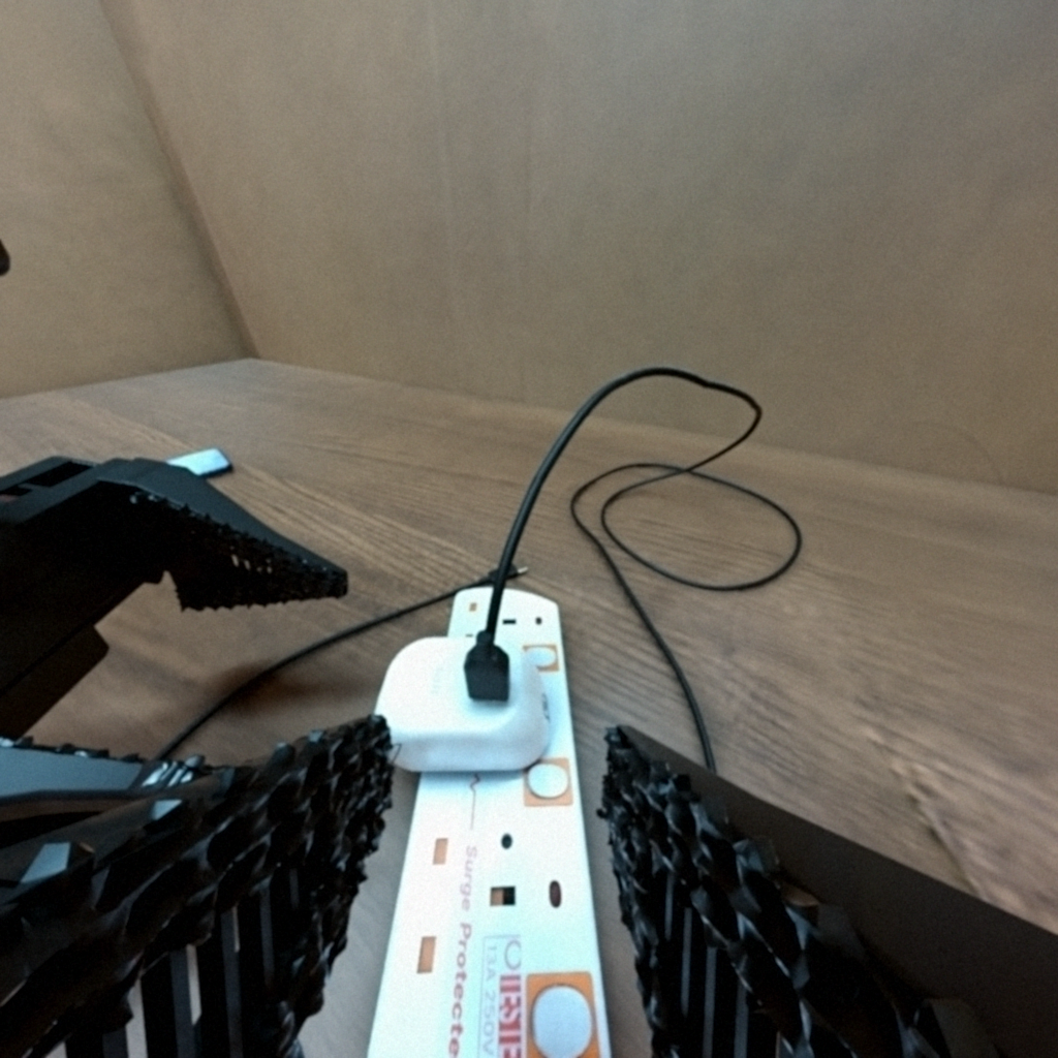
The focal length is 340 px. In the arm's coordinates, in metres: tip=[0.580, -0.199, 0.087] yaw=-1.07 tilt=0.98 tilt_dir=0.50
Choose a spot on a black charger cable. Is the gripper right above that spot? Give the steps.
Black charger cable: pixel (638, 375)
Spot straight below the gripper: (511, 850)
Gap right in the image ≈ 0.052 m
Gap up in the image ≈ 0.126 m
Image right, in the arm's axes = (cos(yaw), sin(yaw)) = (cos(-1.07), sin(-1.07)) = (0.480, -0.877)
Image up, in the arm's axes = (-sin(yaw), cos(yaw)) = (0.877, 0.480)
Move = gap right * image right + gap up * image up = 0.052 * (0.480, -0.877) + 0.126 * (0.877, 0.480) = (0.135, 0.015) m
New position = tip + move = (0.580, -0.199) + (0.135, 0.015) = (0.715, -0.184) m
Length of the move = sqrt(0.135^2 + 0.015^2) = 0.136 m
Lined up (within 0.02 m)? 0.136 >= 0.02, so no
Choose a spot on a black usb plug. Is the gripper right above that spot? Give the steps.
Black usb plug: pixel (483, 681)
Spot straight below the gripper: (511, 850)
Gap right in the image ≈ -0.010 m
Gap up in the image ≈ 0.034 m
Image right, in the arm's axes = (cos(yaw), sin(yaw)) = (cos(-1.07), sin(-1.07)) = (0.480, -0.877)
Image up, in the arm's axes = (-sin(yaw), cos(yaw)) = (0.877, 0.480)
Move = gap right * image right + gap up * image up = -0.010 * (0.480, -0.877) + 0.034 * (0.877, 0.480) = (0.025, 0.025) m
New position = tip + move = (0.580, -0.199) + (0.025, 0.025) = (0.605, -0.174) m
Length of the move = sqrt(0.025^2 + 0.025^2) = 0.035 m
Lined up (within 0.02 m)? 0.035 >= 0.02, so no
